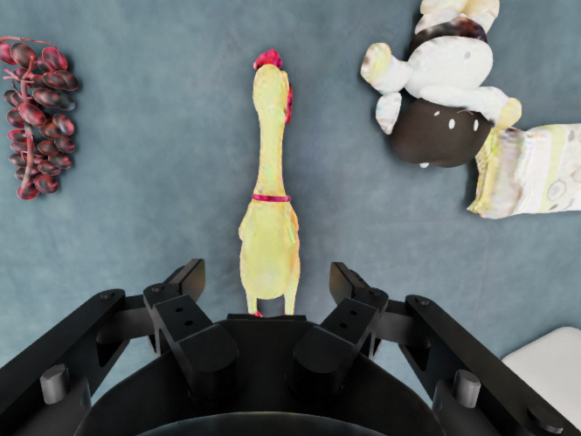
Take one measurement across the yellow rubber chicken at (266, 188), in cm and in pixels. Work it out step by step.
Actual size ≈ 25.1 cm
Opposite edges: (261, 54), (271, 298)
Size in pixels = √((271 - 261)² + (298 - 54)²) = 244 px
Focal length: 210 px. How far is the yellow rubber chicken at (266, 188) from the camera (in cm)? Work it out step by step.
Distance from the camera = focal length × actual size / size in pixels = 210 × 25.1 / 244 = 21.6 cm
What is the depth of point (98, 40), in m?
0.229
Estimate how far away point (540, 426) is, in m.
0.046
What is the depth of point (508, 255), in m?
0.289
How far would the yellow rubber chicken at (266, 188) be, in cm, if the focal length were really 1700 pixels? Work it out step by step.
Distance from the camera = focal length × actual size / size in pixels = 1700 × 25.1 / 244 = 174.9 cm
